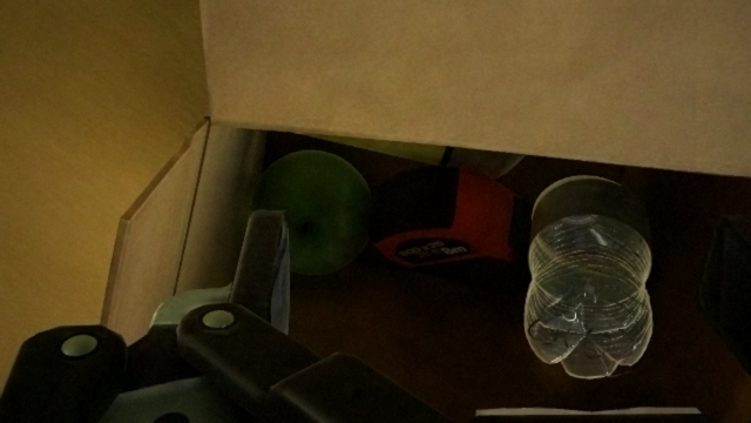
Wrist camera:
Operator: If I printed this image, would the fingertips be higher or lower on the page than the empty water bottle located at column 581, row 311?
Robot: Higher
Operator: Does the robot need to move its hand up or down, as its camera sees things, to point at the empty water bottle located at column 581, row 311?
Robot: down
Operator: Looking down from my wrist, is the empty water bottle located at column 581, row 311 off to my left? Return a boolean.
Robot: False
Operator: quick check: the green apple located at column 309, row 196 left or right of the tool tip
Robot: left
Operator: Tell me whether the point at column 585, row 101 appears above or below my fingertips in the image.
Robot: Above
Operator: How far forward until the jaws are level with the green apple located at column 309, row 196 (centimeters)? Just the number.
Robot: 25.7
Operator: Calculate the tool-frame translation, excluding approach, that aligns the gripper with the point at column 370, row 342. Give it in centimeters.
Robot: left 1.7 / down 18.2
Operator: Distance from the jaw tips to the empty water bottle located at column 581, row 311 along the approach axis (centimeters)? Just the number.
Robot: 16.0
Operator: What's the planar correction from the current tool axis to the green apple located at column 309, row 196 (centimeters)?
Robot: left 5.0 / down 11.1
